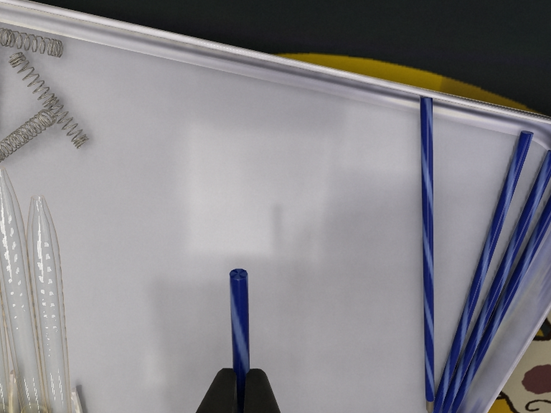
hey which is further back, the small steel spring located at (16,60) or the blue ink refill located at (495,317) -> the blue ink refill
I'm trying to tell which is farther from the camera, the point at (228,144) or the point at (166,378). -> the point at (166,378)
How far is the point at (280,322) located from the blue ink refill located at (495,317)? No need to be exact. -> 7 cm
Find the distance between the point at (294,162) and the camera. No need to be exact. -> 13 cm
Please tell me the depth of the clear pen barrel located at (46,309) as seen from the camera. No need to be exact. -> 14 cm
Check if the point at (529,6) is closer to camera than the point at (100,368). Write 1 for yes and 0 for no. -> 1
